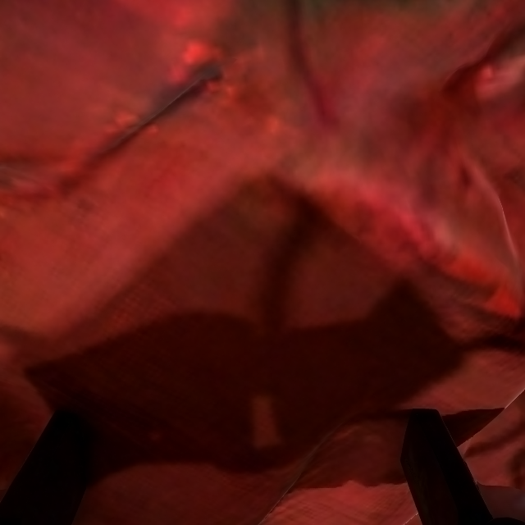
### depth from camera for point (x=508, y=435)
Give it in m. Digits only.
0.159

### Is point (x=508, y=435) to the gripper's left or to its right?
right

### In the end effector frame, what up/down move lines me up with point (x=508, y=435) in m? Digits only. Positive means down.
0.025

